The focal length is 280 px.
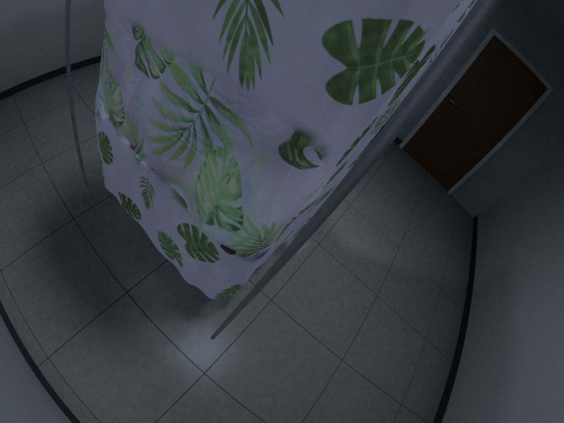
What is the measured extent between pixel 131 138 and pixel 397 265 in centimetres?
216.0

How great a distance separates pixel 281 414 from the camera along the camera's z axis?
1236 millimetres

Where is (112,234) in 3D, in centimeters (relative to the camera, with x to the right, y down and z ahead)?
(-102.1, 13.7, 146.0)

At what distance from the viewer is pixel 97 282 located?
126.9 cm

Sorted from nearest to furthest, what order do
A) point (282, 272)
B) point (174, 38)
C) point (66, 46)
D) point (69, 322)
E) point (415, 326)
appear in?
point (174, 38)
point (66, 46)
point (69, 322)
point (282, 272)
point (415, 326)

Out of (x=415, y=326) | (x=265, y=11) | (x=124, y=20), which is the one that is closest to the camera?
(x=265, y=11)

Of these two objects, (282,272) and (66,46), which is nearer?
(66,46)

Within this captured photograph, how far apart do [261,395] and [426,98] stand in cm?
152.0

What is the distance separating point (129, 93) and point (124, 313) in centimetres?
108.8

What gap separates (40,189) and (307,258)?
6.365ft

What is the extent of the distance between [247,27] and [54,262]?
1573 millimetres

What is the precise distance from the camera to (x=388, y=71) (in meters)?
0.45

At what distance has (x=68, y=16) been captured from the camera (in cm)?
67.5

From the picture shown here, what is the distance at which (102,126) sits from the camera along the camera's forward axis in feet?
3.42

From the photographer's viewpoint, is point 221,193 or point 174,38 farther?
point 221,193

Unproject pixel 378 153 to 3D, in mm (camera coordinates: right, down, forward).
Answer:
(131, -78, 356)

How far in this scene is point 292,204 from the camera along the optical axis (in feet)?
2.36

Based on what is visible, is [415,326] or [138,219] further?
[415,326]

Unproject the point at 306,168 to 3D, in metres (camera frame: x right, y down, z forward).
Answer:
(0.055, -0.096, 0.621)

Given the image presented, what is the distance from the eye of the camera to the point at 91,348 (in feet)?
3.49

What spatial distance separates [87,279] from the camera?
4.102ft

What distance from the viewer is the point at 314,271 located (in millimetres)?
1876

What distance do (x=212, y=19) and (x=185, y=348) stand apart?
1423 millimetres
